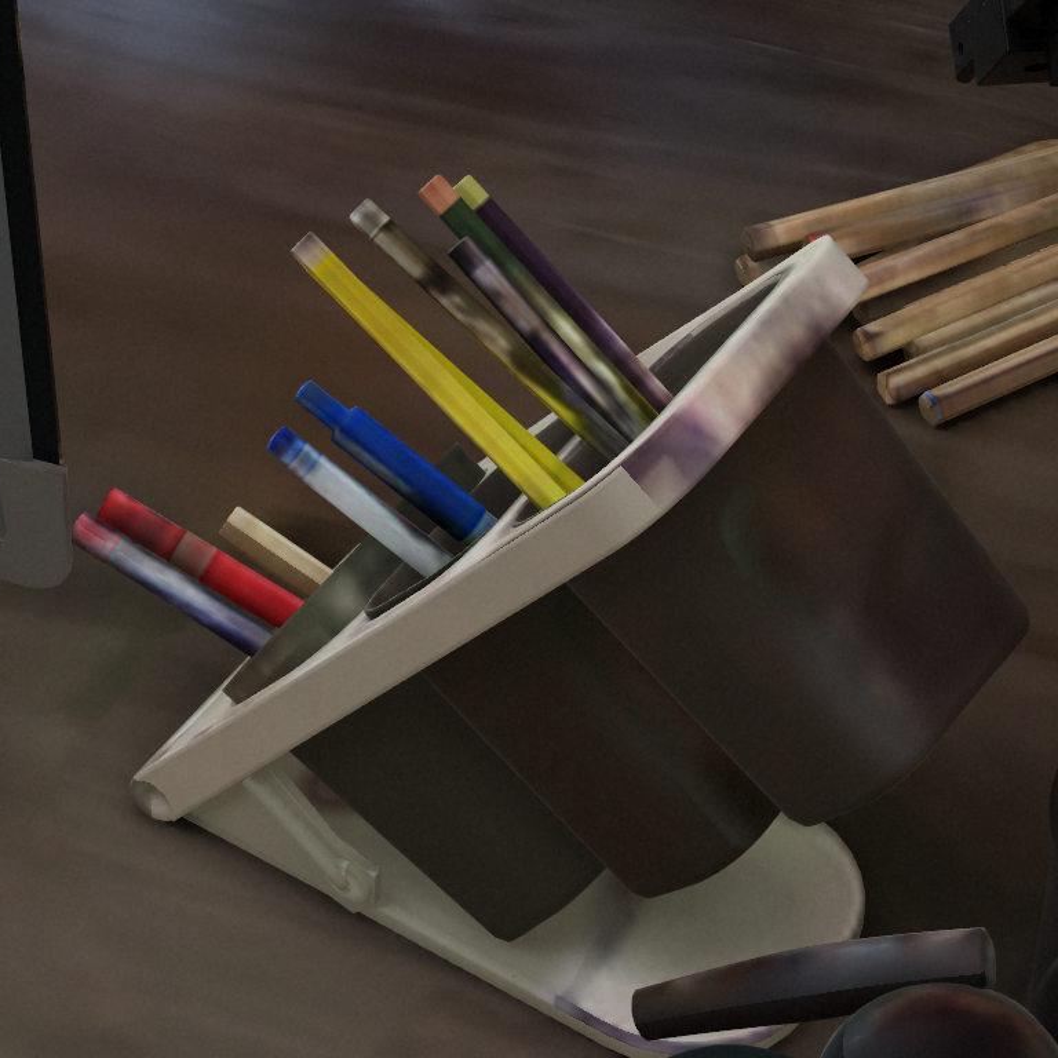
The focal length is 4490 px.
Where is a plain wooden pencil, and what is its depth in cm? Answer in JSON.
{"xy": [938, 400], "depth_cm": 126.1}
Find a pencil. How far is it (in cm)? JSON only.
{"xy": [423, 274], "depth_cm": 104.3}
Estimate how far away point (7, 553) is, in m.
1.11
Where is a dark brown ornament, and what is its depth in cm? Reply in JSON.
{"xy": [903, 981], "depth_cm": 91.3}
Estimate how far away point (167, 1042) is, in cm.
110.5
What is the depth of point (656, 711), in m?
1.05
